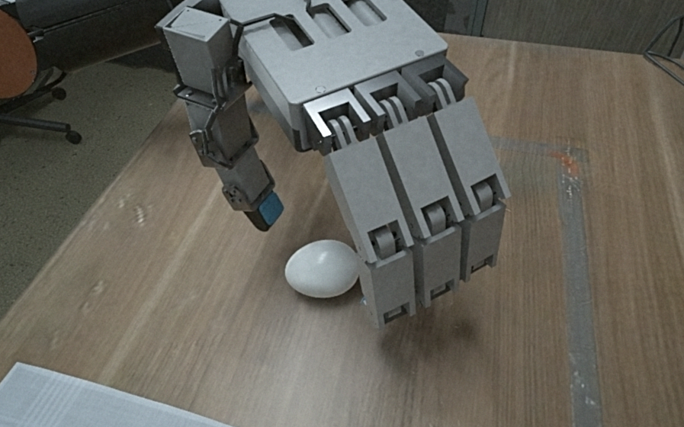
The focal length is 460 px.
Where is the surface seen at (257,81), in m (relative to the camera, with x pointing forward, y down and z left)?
(0.294, -0.081, 0.052)

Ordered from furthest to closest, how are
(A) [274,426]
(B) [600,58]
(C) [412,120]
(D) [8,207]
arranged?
(D) [8,207], (B) [600,58], (A) [274,426], (C) [412,120]

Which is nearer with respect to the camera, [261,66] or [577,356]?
[261,66]

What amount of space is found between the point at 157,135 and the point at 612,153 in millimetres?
499

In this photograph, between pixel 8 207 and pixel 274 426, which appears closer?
pixel 274 426

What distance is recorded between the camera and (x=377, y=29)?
28.0cm

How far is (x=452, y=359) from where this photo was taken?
1.126ft

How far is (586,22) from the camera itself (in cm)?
175.9

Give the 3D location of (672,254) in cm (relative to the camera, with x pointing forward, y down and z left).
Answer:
(40.0, 3.7, -29.3)

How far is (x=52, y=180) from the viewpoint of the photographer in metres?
1.854

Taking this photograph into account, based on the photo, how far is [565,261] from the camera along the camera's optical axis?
399 mm

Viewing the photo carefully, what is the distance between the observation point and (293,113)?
25.1cm

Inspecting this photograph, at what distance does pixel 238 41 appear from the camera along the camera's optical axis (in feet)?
0.923

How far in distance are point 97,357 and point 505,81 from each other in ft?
1.745

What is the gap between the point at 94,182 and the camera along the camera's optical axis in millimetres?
1836

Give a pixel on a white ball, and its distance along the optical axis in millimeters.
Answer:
(323, 261), 354 millimeters

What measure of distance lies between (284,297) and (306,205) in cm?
10.6

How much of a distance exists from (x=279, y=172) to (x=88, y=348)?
0.236 metres
